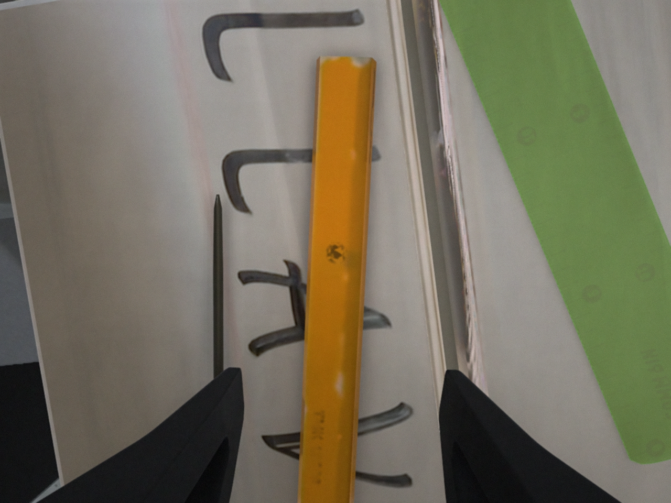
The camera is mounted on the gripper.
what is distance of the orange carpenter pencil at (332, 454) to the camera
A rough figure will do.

6 in.

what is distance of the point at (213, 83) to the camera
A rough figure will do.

6 in.

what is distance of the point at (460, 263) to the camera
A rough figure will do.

6 in.

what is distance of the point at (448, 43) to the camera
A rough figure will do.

6 in.

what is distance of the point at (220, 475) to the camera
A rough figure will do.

4 in.

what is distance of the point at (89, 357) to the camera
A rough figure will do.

6 in.

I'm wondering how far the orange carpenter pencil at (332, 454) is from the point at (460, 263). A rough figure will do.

3 in.

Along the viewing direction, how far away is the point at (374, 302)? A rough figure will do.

6 in.

